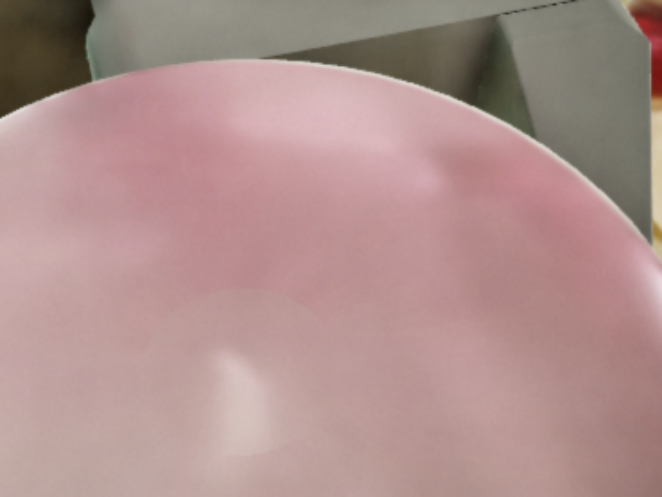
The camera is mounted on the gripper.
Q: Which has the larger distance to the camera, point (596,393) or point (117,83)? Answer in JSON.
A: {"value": "point (117,83)"}
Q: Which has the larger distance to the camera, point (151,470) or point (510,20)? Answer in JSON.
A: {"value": "point (510,20)"}
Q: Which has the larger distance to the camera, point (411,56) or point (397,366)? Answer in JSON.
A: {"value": "point (411,56)"}
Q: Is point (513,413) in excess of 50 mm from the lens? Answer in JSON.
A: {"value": true}
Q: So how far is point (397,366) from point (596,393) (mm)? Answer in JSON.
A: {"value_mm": 16}
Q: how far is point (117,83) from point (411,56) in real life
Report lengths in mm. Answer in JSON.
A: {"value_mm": 46}
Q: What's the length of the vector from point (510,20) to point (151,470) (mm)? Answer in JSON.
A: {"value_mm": 82}
